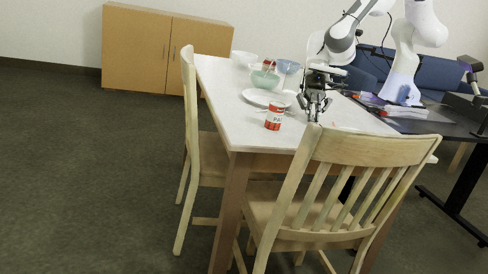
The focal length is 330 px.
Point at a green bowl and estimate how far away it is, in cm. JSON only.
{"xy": [257, 80], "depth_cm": 142.5}
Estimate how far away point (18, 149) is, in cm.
202.7
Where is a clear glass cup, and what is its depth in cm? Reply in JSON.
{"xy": [297, 72], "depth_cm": 147.7}
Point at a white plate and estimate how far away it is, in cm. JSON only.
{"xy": [264, 98], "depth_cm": 136.9}
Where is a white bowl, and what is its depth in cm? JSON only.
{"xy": [237, 56], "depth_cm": 176.6}
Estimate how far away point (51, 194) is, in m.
1.711
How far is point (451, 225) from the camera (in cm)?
218.9
